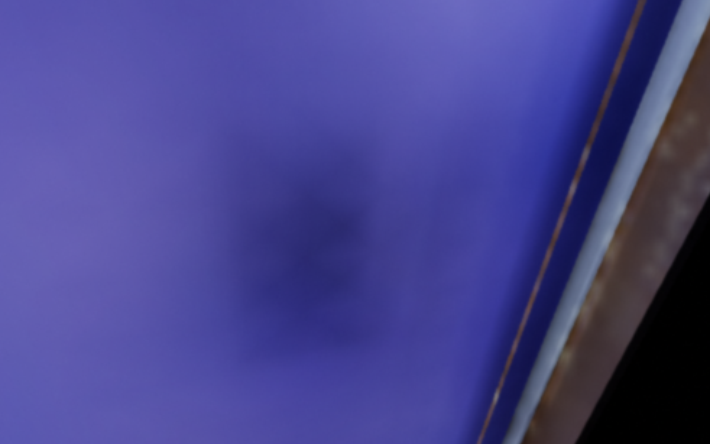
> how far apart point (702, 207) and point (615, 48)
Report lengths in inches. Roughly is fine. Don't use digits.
Three inches
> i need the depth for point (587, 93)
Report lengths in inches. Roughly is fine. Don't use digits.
Nine inches
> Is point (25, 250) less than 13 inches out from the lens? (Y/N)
Y
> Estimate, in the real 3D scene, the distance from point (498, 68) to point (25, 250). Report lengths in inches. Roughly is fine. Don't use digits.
Seven inches
